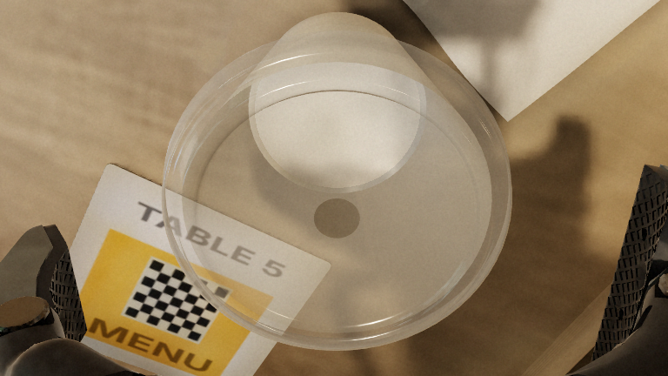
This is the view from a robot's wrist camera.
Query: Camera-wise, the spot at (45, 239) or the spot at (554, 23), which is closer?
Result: The spot at (45, 239).
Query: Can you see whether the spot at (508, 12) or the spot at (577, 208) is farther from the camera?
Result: The spot at (577, 208).
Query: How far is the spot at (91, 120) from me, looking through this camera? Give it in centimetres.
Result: Approx. 25.4 cm.
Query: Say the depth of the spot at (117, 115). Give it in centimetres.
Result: Approx. 25.3 cm.
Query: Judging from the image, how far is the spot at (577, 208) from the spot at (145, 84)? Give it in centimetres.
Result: Approx. 20.3 cm.
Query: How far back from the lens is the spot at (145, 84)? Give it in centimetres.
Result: Approx. 24.6 cm.
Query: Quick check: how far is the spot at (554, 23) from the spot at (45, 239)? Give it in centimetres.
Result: Approx. 20.0 cm.
